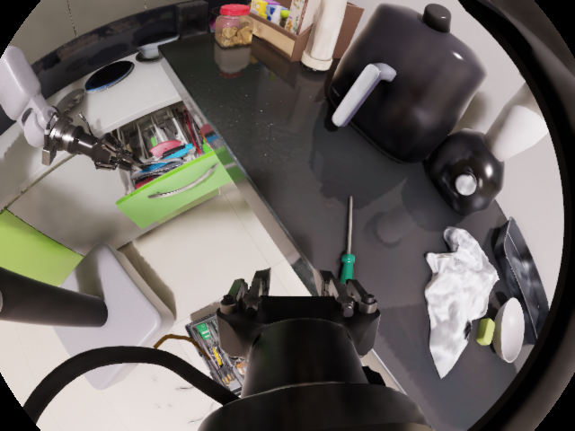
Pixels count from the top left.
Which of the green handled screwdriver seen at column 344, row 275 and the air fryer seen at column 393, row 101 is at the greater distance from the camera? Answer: air fryer
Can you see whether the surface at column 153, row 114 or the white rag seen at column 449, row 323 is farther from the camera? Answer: surface at column 153, row 114
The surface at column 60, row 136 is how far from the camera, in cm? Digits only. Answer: 28.7
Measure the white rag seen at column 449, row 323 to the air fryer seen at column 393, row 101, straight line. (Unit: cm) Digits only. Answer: 38.0
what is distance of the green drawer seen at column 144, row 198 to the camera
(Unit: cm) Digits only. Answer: 47.7
